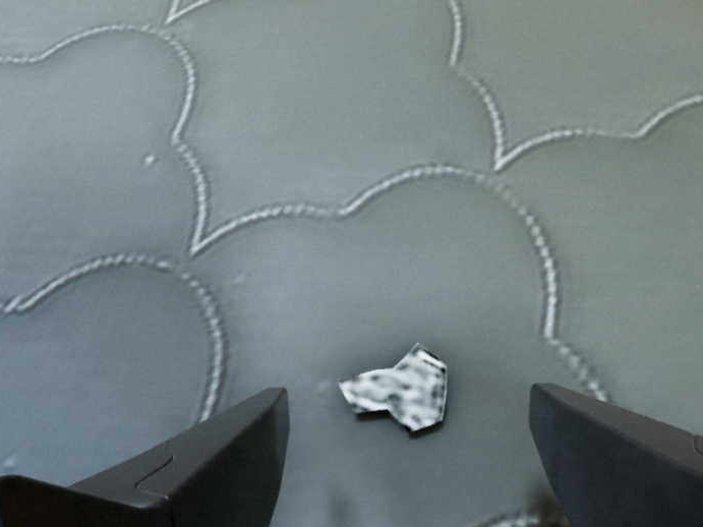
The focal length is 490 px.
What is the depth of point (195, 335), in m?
0.161
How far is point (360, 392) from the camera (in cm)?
14.6
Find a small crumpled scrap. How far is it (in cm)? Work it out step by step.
Location: (411, 399)
Edge pixels: (369, 410), (446, 373)
Size in the image = √((446 - 369)² + (410 - 373)²) = 85 px
Real size ≈ 2.6 cm
Depth = focal length × real size / size in the image = 490 × 2.6 / 85 = 15.0 cm
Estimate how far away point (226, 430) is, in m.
0.077
